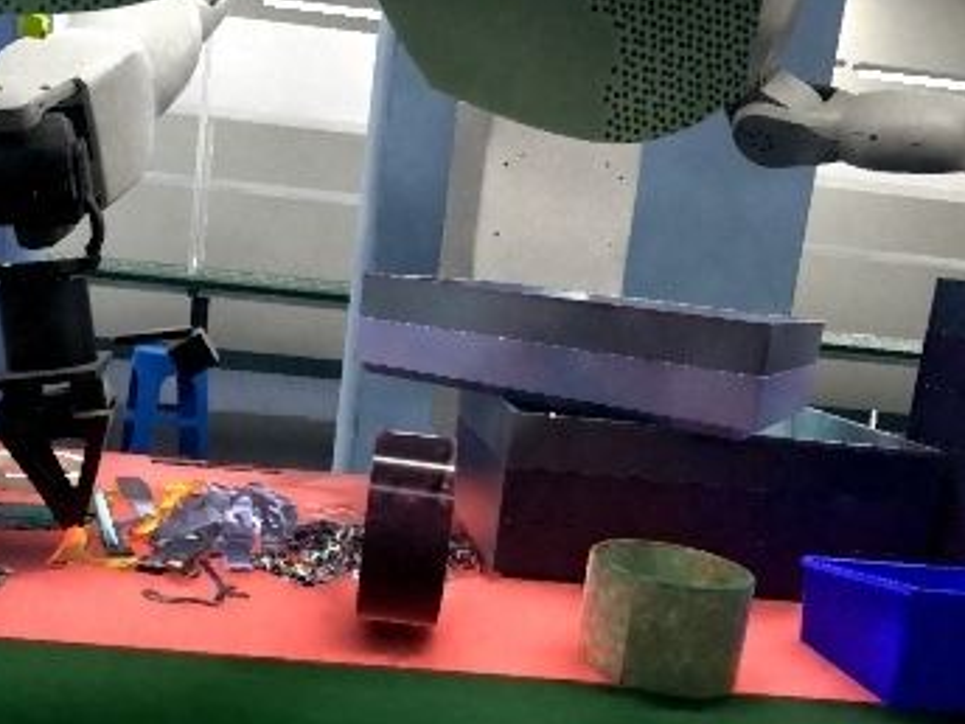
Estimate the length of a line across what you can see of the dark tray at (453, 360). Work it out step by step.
True span ≈ 35.0 cm
Opposite edges: (353, 357), (807, 406)
Apparent span = √((807 - 353)² + (406 - 357)²) = 457 px
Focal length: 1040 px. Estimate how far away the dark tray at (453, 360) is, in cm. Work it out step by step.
Distance = focal length × true span / apparent span = 1040 × 35.0 / 457 = 79.6 cm
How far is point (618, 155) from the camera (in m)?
1.17
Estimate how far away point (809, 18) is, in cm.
207.5
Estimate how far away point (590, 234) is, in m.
1.18
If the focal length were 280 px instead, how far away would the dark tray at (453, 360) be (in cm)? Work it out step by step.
Distance = focal length × true span / apparent span = 280 × 35.0 / 457 = 21.4 cm
